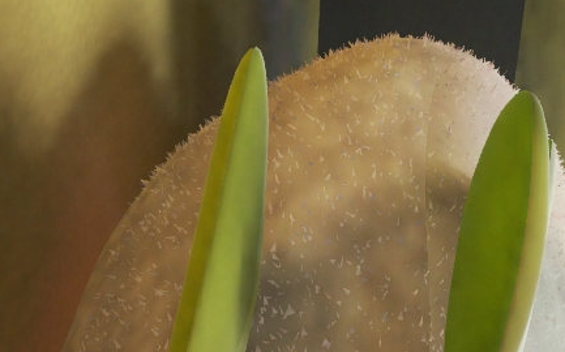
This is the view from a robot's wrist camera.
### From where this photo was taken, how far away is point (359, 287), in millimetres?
Around 148 millimetres.

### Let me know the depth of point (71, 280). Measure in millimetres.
Estimated at 197 millimetres.

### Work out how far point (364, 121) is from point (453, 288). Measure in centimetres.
~5.2 centimetres

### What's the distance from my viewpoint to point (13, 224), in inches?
The camera is 6.5 inches from point (13, 224).

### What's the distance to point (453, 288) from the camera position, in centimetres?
About 13.0 centimetres from the camera.

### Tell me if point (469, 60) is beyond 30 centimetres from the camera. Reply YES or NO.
NO

